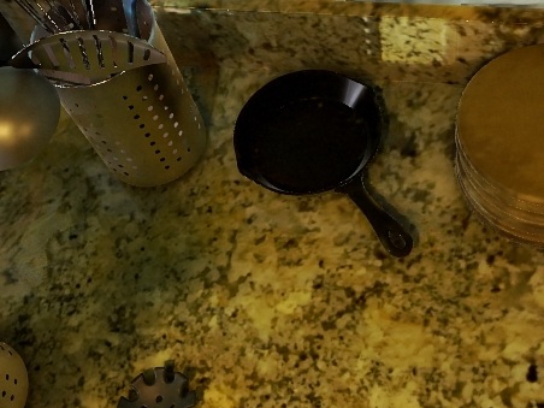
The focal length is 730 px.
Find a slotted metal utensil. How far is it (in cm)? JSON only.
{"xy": [123, 65], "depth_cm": 62.0}
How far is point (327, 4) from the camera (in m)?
0.74
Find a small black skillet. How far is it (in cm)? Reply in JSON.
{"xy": [296, 112], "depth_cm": 80.9}
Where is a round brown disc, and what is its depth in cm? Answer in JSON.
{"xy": [480, 183], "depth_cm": 66.5}
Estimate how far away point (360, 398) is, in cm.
65.7
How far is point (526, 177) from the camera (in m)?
0.64
